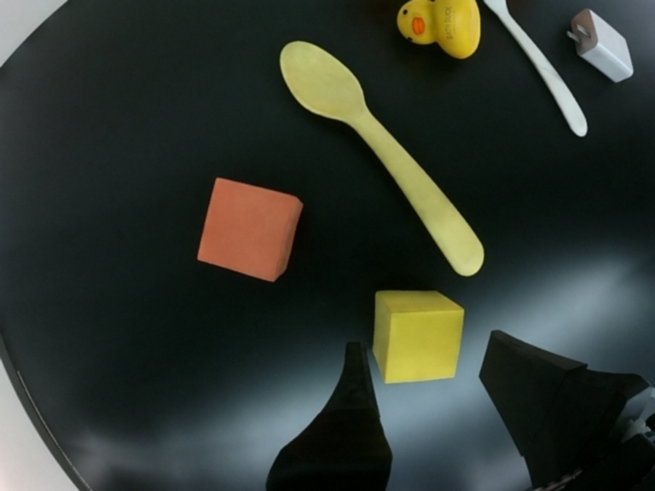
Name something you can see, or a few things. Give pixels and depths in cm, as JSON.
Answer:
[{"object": "yellow block", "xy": [431, 332], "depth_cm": 11.6}, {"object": "salmon orange block", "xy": [263, 238], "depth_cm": 11.2}, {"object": "yellow spoon", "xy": [315, 77], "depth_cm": 13.8}, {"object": "yellow rubber duck", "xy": [445, 19], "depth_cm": 10.6}, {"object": "white charger plug", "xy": [586, 37], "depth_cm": 12.3}, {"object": "white fork", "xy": [541, 60], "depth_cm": 13.5}]

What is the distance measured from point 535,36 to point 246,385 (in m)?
0.312

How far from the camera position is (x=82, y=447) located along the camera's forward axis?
160mm

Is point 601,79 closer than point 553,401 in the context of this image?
No

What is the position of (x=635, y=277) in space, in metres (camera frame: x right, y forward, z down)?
(0.269, 0.152, 0.028)

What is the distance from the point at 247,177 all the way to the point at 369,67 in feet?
0.300

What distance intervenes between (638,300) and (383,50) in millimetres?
298

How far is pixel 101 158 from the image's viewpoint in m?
0.144

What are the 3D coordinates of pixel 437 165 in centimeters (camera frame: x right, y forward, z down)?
(5.9, 14.6, -4.3)

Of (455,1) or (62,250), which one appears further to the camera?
(62,250)

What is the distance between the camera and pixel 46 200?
0.145 metres

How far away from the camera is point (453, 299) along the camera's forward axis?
5.95 inches

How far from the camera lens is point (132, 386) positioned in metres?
0.154

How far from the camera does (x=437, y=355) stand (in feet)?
0.383

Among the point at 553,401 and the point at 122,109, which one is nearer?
the point at 553,401

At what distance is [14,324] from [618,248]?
1.720ft

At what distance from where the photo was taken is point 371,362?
153 mm

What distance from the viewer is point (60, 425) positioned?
0.159 m
